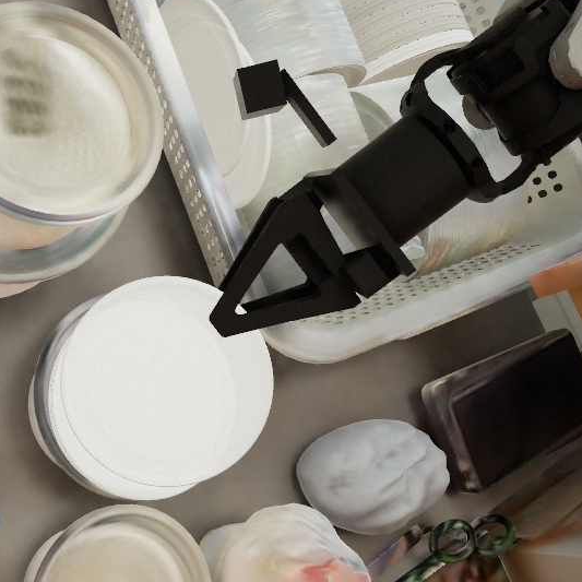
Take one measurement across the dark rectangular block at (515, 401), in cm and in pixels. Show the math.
Physical span ≈ 9.4 cm
Endpoints: (496, 354), (540, 458)
Apparent span = √((540 − 496)² + (458 − 354)²) = 113 px
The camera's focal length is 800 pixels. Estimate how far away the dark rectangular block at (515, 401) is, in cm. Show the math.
Depth = focal length × physical span ÷ apparent span = 800 × 9.4 ÷ 113 = 66.5 cm
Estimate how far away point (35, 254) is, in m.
0.420
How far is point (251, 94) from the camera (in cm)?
42.4
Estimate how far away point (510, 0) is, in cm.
47.8
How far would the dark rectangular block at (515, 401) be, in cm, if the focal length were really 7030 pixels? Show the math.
Depth = focal length × physical span ÷ apparent span = 7030 × 9.4 ÷ 113 = 584.8 cm
